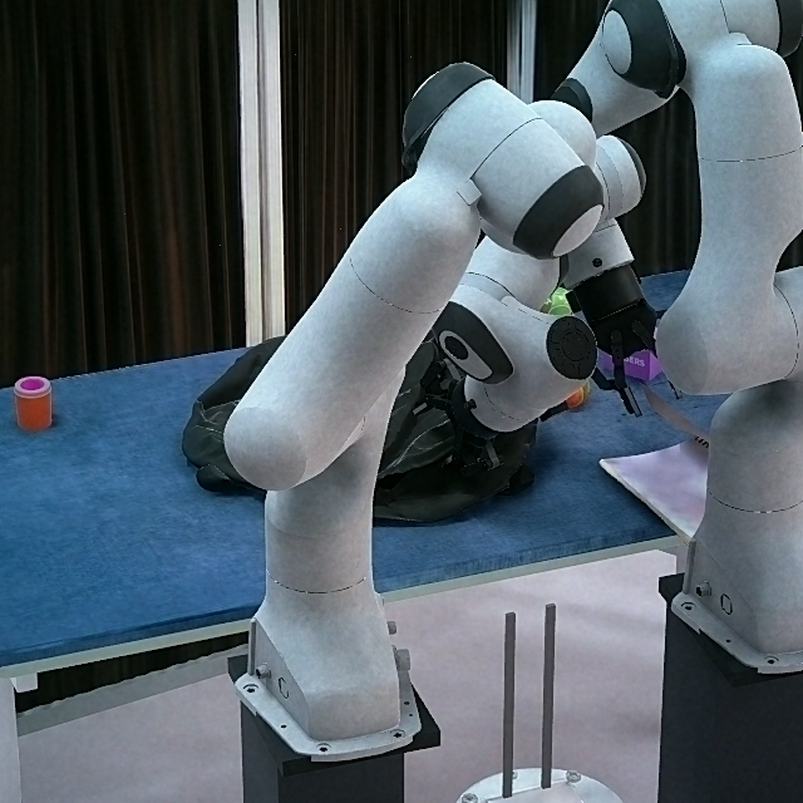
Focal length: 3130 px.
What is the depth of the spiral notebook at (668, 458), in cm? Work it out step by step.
Actual size ≈ 10.8 cm
Opposite edges: (637, 498), (695, 425)
Size in pixels = √((695 - 637)² + (498 - 425)²) = 93 px
Depth = focal length × actual size / size in pixels = 3130 × 10.8 / 93 = 363.5 cm
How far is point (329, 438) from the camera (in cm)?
307.6
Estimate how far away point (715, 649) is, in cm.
336.1
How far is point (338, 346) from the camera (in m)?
3.046
